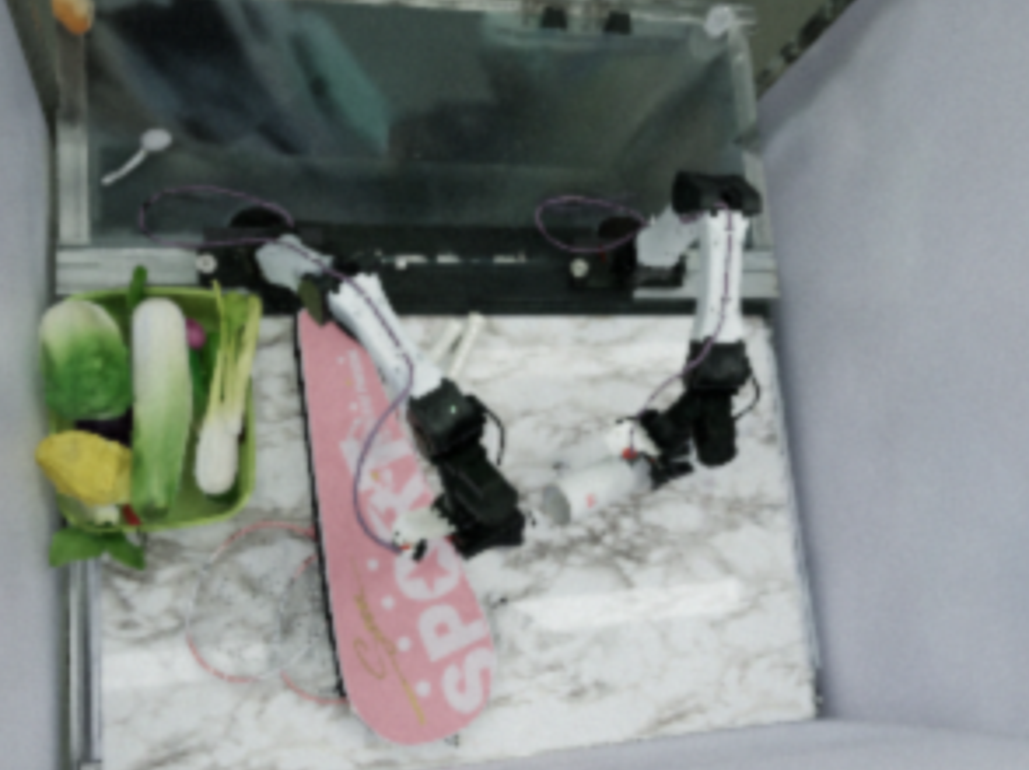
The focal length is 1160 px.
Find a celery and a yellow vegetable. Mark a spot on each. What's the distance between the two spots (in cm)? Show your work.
Celery: pixel (218, 460), depth: about 165.3 cm
Yellow vegetable: pixel (75, 474), depth: about 154.1 cm
Offset across the image: about 15.5 cm
Depth offset = 165.3 - 154.1 = 11.2 cm
Distance = sqrt(offset across the image^2 + depth offset^2) = sqrt(15.5^2 + 11.2^2) = 19.1 cm
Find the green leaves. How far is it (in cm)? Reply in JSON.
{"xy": [113, 544], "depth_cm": 160.3}
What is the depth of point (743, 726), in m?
1.908
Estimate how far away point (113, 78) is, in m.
1.846
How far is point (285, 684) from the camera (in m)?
1.718
